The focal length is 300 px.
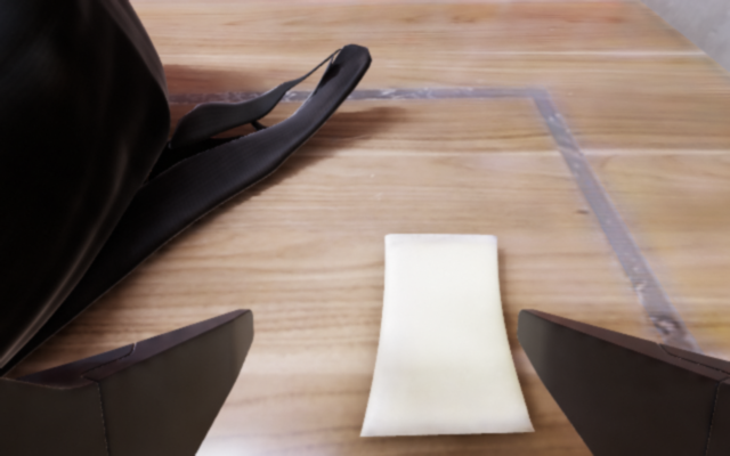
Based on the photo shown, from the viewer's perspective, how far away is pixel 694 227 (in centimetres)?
22.3

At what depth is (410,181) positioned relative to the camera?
0.250 meters

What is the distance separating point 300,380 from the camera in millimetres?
168

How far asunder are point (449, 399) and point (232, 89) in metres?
0.349

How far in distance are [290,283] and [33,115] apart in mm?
150

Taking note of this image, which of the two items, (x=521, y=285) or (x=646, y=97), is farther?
(x=646, y=97)

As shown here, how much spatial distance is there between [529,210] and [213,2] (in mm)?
529

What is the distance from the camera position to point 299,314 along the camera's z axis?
0.620 ft

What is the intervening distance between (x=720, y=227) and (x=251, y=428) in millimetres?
347

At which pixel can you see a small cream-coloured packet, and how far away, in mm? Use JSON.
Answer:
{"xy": [423, 380], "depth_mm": 143}

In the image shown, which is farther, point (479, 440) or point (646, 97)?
point (646, 97)

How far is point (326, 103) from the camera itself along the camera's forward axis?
237 mm

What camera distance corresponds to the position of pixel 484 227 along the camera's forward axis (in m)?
0.224

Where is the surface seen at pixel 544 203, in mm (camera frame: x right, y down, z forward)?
(142, -19, 237)

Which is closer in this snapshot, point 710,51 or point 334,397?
point 334,397

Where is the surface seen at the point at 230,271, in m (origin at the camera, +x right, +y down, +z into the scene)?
(-0.092, 0.030, 0.205)

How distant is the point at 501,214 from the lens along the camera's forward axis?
0.231m

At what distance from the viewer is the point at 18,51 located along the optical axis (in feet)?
0.458
